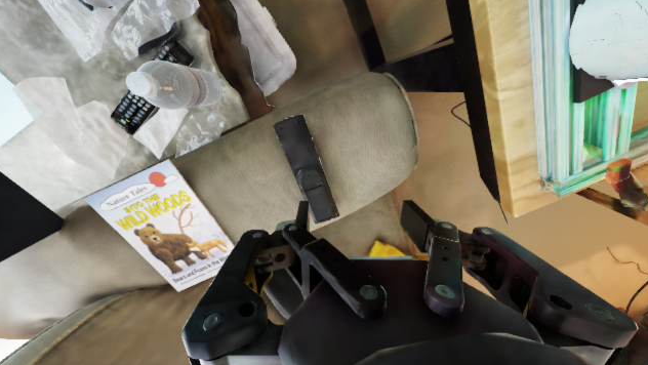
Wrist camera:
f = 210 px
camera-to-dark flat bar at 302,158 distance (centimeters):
33.5
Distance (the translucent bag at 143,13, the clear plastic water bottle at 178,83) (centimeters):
17.4
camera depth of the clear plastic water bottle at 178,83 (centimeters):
27.7
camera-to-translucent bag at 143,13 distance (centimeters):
33.0
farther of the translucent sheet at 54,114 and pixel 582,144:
translucent sheet at 54,114
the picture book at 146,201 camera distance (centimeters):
34.7
